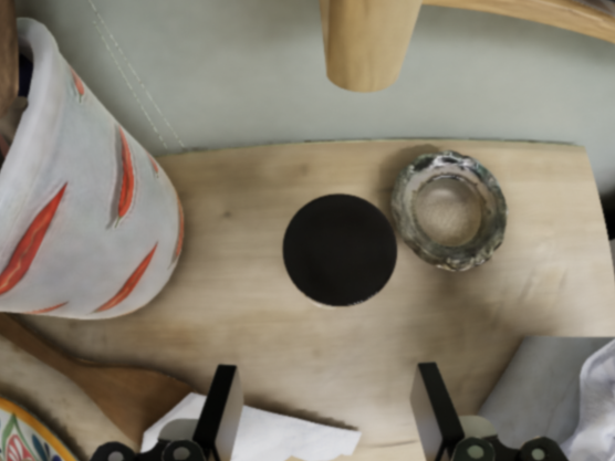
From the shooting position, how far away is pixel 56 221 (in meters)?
0.12

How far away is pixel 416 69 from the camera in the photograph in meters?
0.20

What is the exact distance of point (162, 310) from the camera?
250 mm

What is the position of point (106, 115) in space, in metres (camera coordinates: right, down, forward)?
(-0.105, -0.060, 0.159)

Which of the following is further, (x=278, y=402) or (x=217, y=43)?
(x=278, y=402)

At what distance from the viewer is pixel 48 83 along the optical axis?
0.10 metres

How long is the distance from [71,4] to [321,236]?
0.561 ft

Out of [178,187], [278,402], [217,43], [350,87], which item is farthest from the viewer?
[178,187]

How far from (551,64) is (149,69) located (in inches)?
10.19

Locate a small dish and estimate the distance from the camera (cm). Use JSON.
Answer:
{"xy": [461, 197], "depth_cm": 26.0}

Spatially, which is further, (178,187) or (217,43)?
(178,187)

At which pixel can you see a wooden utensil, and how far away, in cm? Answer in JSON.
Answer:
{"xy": [122, 399], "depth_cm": 22.4}

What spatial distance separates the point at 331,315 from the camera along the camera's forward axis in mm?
247

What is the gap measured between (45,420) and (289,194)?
11.88 inches

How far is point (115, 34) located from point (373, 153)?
0.674 ft

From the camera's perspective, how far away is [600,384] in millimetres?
115

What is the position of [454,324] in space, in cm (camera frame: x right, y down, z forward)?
(10.9, 7.0, 24.2)

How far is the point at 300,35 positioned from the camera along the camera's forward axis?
0.17 metres

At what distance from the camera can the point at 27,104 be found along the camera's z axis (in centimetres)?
9.2
